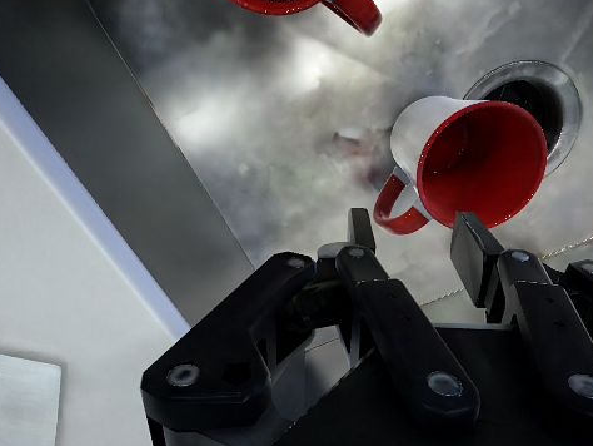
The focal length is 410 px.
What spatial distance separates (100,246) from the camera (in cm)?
21.9

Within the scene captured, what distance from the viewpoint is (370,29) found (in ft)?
0.84

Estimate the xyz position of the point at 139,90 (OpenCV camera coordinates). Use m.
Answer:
(-0.125, -0.106, 0.340)

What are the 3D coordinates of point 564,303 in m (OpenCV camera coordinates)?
(0.062, 0.019, 0.088)

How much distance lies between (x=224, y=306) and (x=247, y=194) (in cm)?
28.6

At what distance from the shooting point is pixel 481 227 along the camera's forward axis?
0.14 m

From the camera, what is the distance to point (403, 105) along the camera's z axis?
0.35 m

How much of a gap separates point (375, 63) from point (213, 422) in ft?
1.06

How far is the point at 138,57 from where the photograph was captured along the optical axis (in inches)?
13.24

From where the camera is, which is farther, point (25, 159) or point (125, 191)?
point (125, 191)

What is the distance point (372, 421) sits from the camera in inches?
2.75

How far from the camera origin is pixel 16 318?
238 millimetres

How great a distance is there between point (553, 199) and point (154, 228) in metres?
0.36

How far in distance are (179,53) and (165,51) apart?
0.035 ft

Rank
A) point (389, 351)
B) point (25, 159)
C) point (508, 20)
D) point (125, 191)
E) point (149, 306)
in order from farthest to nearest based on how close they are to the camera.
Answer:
point (508, 20), point (125, 191), point (149, 306), point (25, 159), point (389, 351)

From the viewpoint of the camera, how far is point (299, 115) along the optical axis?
35.3 cm

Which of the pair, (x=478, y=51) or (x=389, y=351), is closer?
(x=389, y=351)
